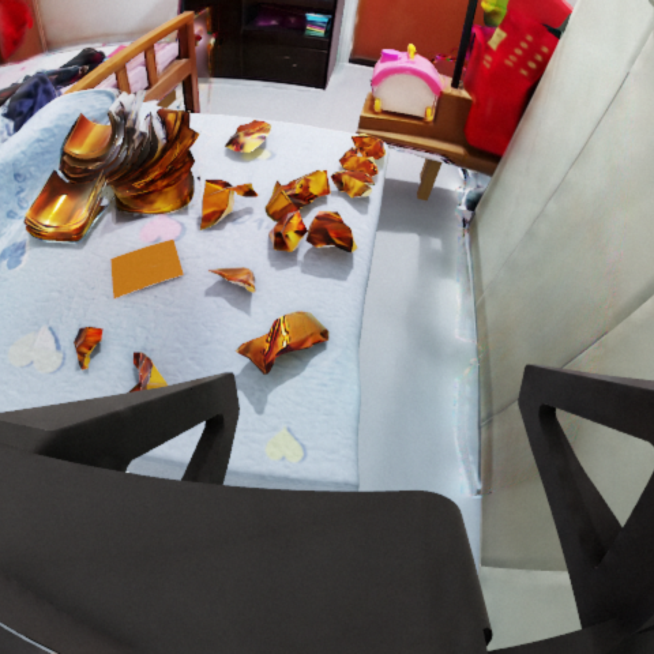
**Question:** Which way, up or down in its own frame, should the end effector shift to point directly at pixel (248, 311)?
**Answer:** To aim directly at pixel (248, 311), the end effector must shift, in its own frame, down.

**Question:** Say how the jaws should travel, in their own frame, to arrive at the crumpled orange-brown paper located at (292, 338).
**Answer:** Move 8.2 centimeters to the left, 11.8 centimeters down and 31.3 centimeters forward.

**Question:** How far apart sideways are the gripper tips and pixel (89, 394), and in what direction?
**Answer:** Estimate: 33.6 centimeters to the left.

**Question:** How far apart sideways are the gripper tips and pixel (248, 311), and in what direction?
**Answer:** Estimate: 14.8 centimeters to the left.

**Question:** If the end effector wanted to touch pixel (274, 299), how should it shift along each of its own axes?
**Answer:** The TCP reaches pixel (274, 299) after a tool-frame translation of 11.6 centimeters to the left, 9.3 centimeters down and 38.8 centimeters forward.

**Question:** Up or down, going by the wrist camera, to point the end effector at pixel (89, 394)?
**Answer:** Nudge it down.

